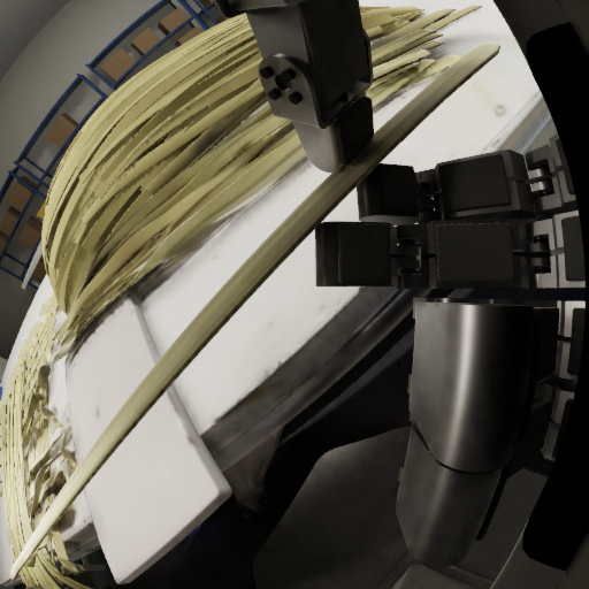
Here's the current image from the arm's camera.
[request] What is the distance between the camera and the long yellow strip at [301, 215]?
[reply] 10.2 cm
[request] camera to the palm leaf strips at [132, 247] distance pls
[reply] 31.3 cm
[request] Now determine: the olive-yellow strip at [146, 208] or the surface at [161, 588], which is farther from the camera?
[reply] the surface at [161, 588]
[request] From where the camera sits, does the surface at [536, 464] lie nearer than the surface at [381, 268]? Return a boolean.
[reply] false
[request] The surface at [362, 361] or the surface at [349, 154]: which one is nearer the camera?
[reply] the surface at [349, 154]
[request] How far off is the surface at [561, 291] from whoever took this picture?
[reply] 67.1 cm
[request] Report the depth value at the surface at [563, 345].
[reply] 6.5 cm
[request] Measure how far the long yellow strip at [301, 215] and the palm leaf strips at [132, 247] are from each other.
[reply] 28.8 cm
